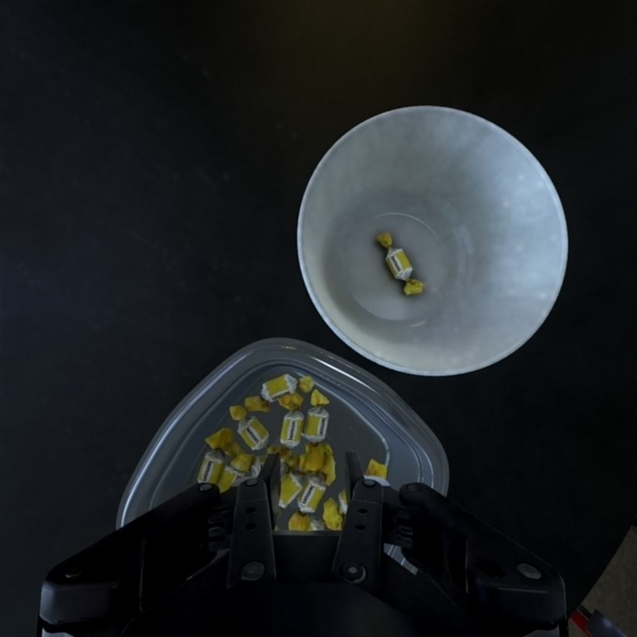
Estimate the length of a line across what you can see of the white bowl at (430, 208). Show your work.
Real size ≈ 16.2 cm
Edge pixels: (297, 240), (567, 240)
Size in the image = 567 − 297 = 270 px
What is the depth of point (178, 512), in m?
0.10
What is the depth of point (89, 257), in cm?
22.7
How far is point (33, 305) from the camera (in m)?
0.22
